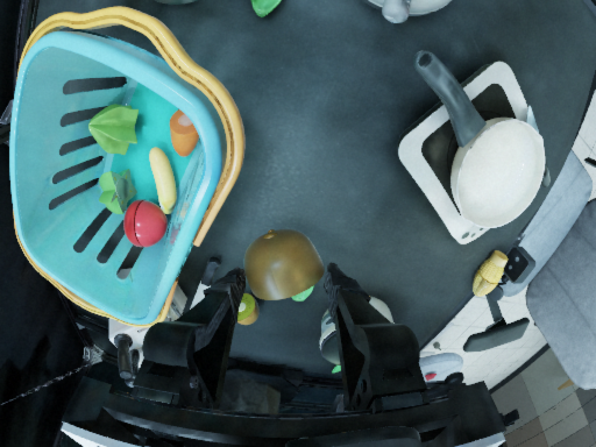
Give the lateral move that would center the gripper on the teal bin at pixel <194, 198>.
Left 5.2 centimetres
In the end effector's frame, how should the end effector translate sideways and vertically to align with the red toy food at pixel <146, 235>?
Left 15.6 centimetres, down 3.0 centimetres
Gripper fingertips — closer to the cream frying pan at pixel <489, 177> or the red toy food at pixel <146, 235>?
The red toy food
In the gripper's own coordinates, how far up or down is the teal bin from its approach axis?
Up 4.3 centimetres
